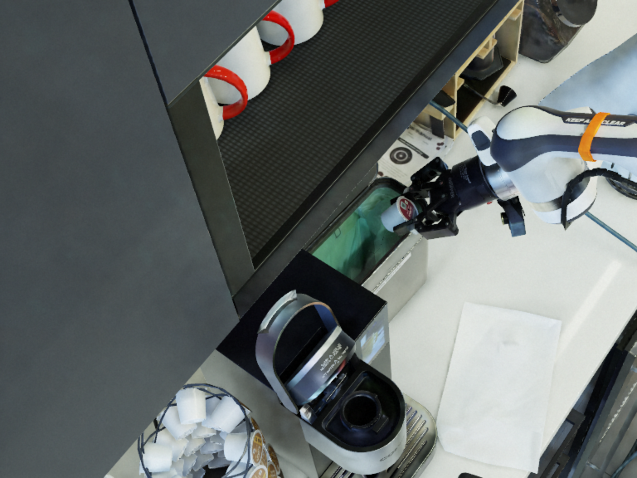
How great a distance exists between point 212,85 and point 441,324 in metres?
0.74

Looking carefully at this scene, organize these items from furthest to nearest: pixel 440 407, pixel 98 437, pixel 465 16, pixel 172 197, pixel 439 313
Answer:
pixel 439 313 → pixel 440 407 → pixel 465 16 → pixel 98 437 → pixel 172 197

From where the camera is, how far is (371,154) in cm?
106.4

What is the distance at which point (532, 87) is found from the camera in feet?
6.29

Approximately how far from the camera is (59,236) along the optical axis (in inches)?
26.39

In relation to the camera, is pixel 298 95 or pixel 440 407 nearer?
pixel 298 95

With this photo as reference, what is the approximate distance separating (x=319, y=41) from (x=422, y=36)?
127 millimetres

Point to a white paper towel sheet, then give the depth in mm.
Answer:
(509, 398), 1550 mm

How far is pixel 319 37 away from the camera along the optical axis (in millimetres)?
1142

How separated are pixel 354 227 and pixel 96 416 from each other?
2.642ft

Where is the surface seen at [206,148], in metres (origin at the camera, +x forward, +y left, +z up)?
(0.774, 0.095, 0.077)

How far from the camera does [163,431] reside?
1.37 metres

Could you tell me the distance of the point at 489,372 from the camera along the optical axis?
1580 millimetres

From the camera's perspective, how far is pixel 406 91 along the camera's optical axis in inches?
42.60

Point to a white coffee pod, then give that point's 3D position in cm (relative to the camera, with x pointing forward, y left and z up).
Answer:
(399, 212), at (145.1, -12.8, 4.1)

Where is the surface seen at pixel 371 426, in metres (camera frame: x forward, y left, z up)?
(1.241, -0.071, -0.253)

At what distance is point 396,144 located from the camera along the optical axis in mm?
1859

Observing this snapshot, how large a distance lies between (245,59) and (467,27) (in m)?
0.28

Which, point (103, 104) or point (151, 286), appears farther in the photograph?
point (151, 286)
